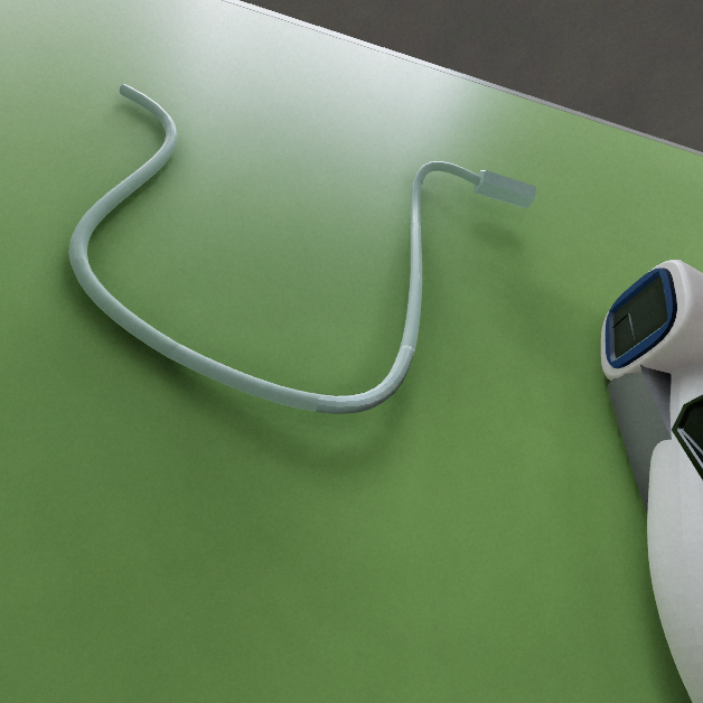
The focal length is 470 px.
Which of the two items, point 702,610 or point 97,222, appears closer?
point 702,610

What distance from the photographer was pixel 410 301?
0.141 metres

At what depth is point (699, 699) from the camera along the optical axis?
90mm

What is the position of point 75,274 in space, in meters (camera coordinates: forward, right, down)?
(0.113, -0.067, -0.019)

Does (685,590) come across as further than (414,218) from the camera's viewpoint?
No

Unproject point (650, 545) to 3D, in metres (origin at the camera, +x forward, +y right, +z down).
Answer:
(0.111, 0.070, 0.046)

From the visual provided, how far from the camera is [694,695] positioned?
0.091m

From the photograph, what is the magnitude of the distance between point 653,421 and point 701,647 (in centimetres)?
5.9

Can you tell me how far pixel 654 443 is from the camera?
0.425 ft

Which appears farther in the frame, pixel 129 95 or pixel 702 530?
pixel 129 95

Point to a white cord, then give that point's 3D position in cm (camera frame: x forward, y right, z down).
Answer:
(322, 403), at (10.6, -0.7, 1.2)

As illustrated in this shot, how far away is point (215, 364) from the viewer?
0.351 feet

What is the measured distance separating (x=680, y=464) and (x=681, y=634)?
0.039m

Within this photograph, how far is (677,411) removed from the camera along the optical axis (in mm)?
129

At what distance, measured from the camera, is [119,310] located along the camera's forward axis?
0.109 m

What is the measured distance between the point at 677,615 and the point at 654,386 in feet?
0.211

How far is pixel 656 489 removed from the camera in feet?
0.387

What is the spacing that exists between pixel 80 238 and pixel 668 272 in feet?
0.577
